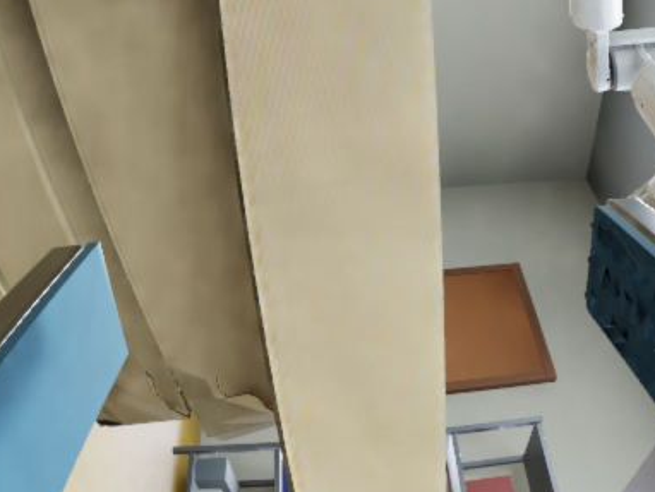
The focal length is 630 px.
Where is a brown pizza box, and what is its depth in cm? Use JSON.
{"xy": [360, 71], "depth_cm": 11.6}
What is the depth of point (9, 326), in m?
0.067
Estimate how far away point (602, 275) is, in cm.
8.9
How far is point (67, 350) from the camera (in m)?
0.075
